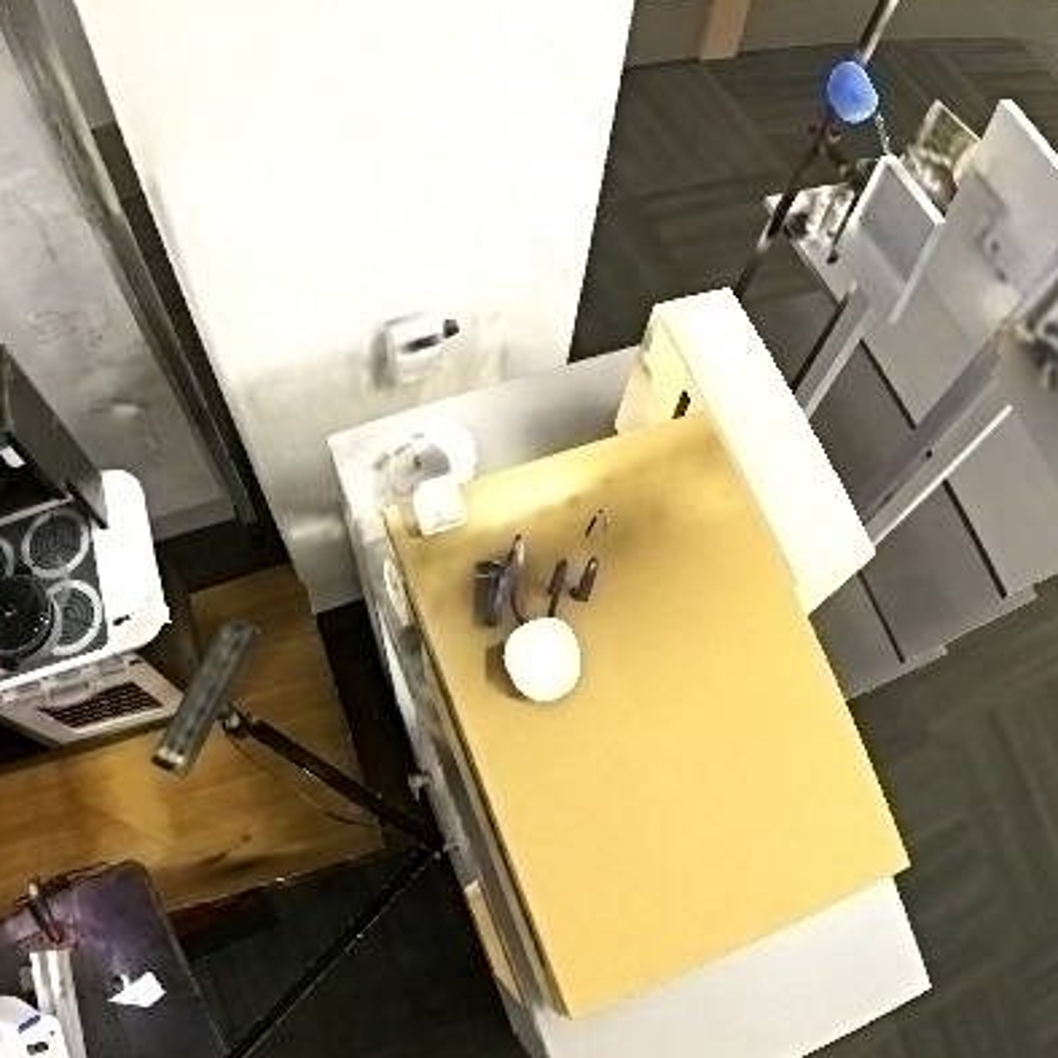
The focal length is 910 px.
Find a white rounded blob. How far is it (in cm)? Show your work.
Position in the image: (538, 661)
Endpoints: (530, 623), (555, 697)
Apparent size = sqrt((555 - 530)^2 + (697 - 623)^2) = 78 px
Real size ≈ 6.7 cm
Depth = focal length * real size / apparent size = 910 * 6.7 / 78 = 78.2 cm
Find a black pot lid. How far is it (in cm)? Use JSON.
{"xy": [1, 621], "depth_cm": 120.5}
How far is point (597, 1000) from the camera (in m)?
0.69
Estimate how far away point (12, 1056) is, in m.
1.01
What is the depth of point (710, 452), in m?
0.83
